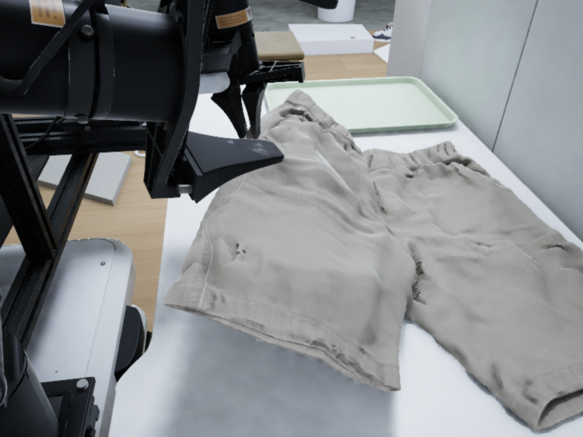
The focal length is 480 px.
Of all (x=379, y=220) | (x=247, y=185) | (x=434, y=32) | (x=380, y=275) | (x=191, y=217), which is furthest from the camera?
(x=434, y=32)

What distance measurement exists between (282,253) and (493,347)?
9.70 inches

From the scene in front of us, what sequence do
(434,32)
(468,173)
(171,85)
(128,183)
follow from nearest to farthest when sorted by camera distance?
(171,85)
(468,173)
(434,32)
(128,183)

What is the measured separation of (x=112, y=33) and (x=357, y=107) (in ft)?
2.71

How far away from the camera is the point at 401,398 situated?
1.496 ft

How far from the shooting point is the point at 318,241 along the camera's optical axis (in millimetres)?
488

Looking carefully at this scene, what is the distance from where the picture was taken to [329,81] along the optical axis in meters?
1.09

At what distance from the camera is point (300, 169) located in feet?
1.89

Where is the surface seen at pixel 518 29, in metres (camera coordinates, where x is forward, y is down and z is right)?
(0.774, -0.307, 0.370)

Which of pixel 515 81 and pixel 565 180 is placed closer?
pixel 565 180

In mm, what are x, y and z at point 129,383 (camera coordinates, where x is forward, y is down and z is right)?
(467, 162, -159)

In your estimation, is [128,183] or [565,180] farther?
[128,183]

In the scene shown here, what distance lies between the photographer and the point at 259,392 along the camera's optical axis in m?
0.46

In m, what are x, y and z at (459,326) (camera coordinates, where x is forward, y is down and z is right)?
(0.510, 0.116, 0.180)

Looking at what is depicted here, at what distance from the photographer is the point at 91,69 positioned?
219mm

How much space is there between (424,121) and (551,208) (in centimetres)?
31.1

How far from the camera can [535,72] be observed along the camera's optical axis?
0.74 m

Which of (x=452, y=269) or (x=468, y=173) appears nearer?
(x=452, y=269)

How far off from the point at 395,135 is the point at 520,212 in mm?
294

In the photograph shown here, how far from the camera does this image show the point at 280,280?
1.413 ft

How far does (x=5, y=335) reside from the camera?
33.0 cm

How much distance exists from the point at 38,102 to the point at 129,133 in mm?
617

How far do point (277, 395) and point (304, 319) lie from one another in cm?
9.8
